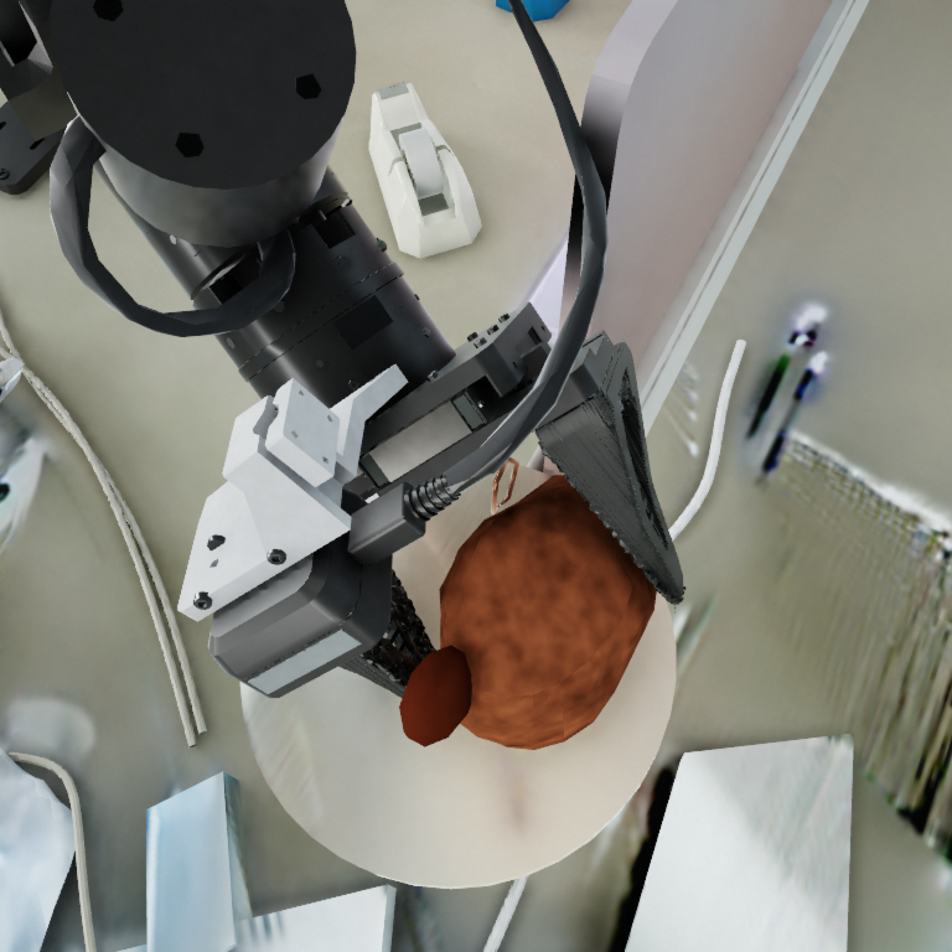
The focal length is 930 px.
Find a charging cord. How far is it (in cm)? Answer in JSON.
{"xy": [123, 503], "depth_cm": 56.2}
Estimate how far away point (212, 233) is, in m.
0.221
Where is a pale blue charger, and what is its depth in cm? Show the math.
Pixel: (208, 909)
Opposite edges: (146, 863), (246, 861)
Apparent span = sqrt((246 - 146)^2 + (863 - 861)^2) = 100 px
Real span: about 4.7 cm
Distance from the camera = focal length * real span / apparent span = 930 * 4.7 / 100 = 43.7 cm
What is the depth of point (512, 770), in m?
0.335
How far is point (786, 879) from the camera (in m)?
0.430
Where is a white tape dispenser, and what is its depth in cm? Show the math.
Pixel: (454, 205)
Opposite edges: (394, 84), (445, 251)
Apparent span = sqrt((445 - 394)^2 + (251 - 84)^2) = 175 px
Real span: about 12.7 cm
Distance from the camera = focal length * real span / apparent span = 930 * 12.7 / 175 = 67.5 cm
